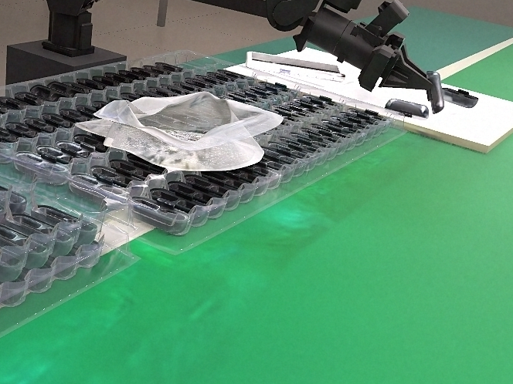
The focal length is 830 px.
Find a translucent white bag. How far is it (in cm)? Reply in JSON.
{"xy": [144, 119], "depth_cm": 97.4}
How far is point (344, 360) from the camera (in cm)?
63.9
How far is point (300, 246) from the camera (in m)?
0.81
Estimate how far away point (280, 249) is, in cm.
80.1
